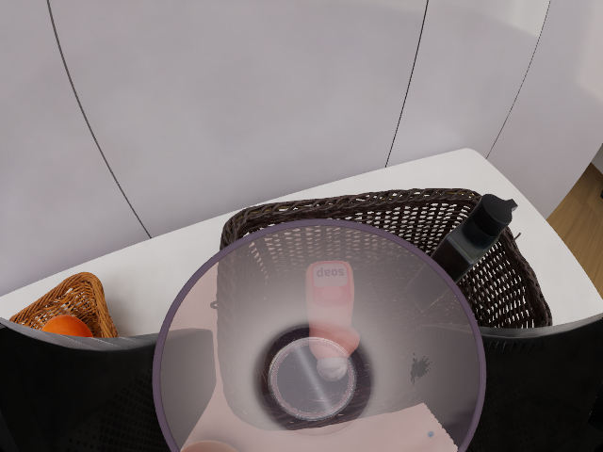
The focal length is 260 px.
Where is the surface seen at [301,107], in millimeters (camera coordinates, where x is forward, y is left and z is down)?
(301, -1, -144)

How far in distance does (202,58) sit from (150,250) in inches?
10.14

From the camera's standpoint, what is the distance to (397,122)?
1.221 feet

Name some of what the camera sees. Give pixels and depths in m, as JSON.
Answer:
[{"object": "dark pump bottle", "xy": [455, 257], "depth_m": 0.190}]

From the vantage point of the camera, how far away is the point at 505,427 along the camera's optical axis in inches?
1.17

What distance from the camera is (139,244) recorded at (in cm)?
33.4

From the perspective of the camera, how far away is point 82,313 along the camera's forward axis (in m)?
0.236

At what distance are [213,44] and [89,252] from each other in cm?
34.7

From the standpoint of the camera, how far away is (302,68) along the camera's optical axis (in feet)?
0.855

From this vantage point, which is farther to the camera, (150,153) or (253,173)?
(253,173)

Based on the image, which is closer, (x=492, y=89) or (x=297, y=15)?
(x=297, y=15)

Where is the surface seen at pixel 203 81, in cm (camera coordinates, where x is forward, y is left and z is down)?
(23.3, 10.2, -15.0)

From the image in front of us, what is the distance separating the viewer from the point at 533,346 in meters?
0.029

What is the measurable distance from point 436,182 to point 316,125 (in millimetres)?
246

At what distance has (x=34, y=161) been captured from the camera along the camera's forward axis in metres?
0.189

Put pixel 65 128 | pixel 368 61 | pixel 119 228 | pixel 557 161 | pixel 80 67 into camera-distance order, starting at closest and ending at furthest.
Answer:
1. pixel 80 67
2. pixel 65 128
3. pixel 368 61
4. pixel 119 228
5. pixel 557 161

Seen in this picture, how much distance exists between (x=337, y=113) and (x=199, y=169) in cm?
19.4

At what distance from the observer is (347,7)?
0.214 m
